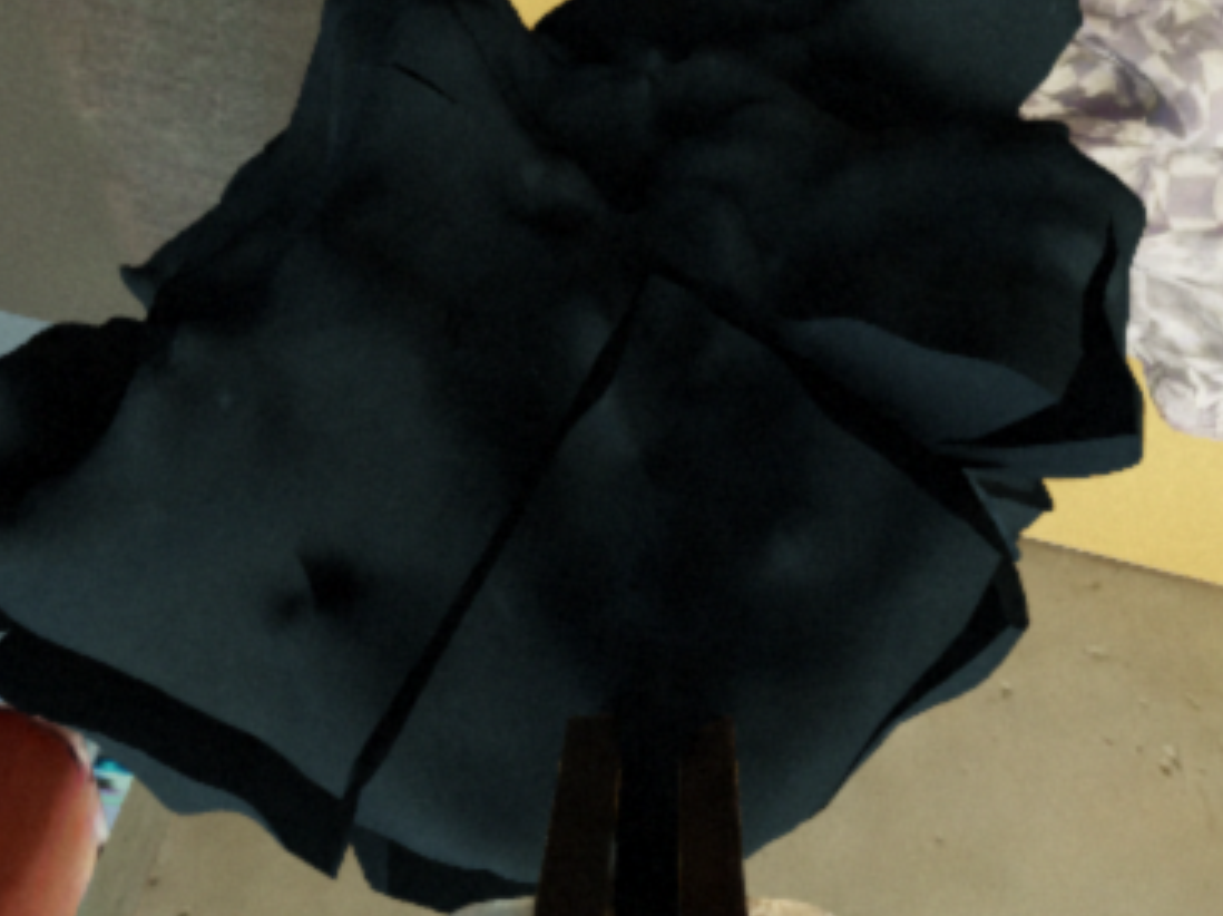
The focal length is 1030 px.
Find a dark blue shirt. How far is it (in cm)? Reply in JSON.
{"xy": [733, 225], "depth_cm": 17.4}
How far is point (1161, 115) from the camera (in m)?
0.345
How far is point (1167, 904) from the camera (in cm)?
50.5
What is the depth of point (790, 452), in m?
0.157
